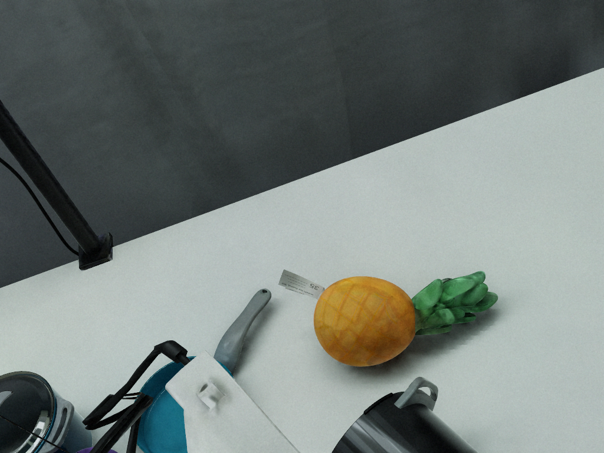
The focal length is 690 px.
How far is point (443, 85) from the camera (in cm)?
153.4
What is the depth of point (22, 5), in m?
1.143
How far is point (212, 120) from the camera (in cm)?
139.8
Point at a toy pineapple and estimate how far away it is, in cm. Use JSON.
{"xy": [353, 332], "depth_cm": 64.1}
